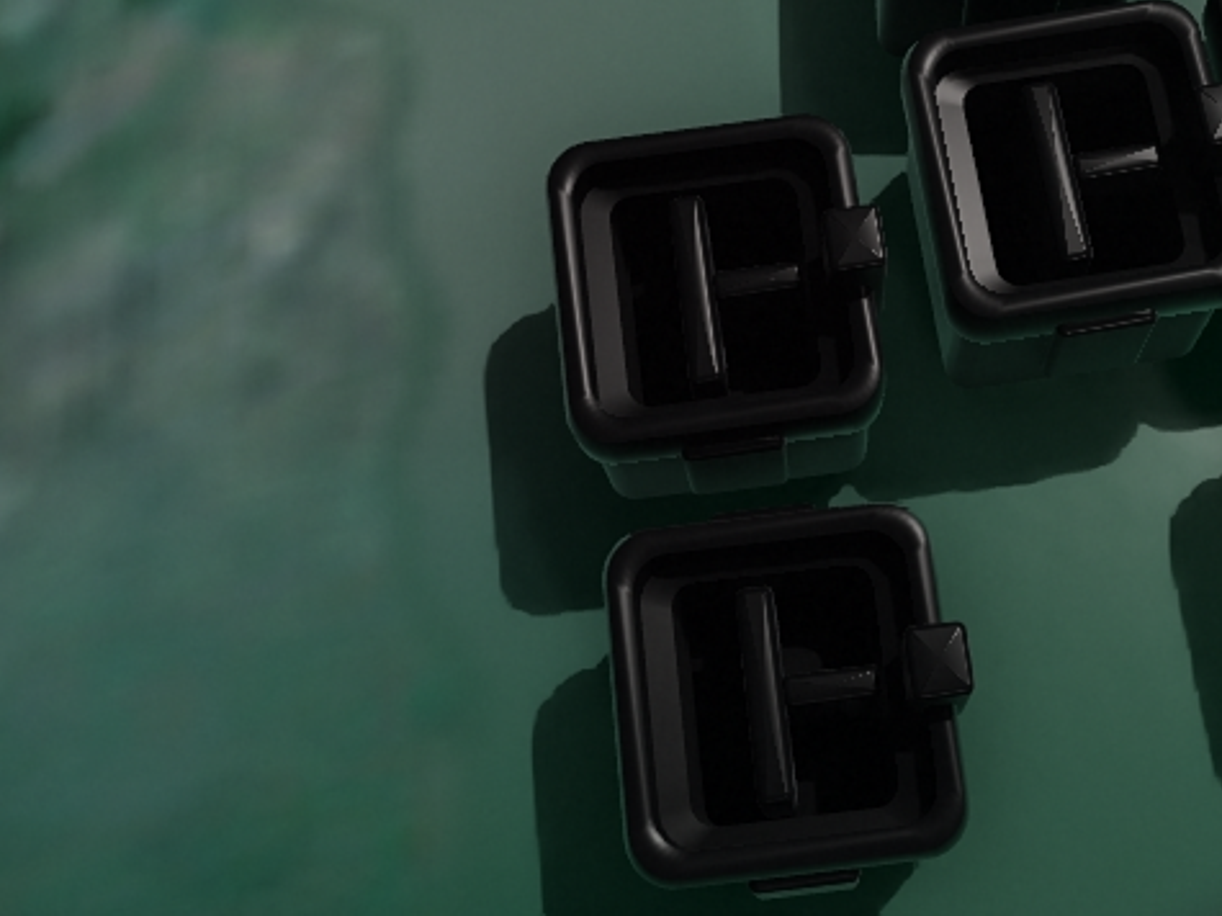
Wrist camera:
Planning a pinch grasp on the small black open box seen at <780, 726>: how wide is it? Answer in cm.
Around 3.0 cm, I'd say.
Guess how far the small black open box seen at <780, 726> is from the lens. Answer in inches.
Depth: 5.8 in.
